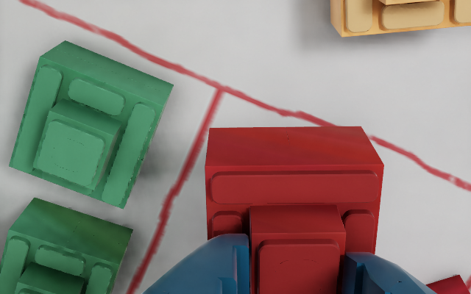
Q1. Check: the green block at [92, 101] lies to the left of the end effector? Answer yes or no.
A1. yes

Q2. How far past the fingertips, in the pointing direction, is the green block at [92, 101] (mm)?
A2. 43

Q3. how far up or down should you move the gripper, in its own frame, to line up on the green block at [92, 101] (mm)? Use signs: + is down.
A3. -17

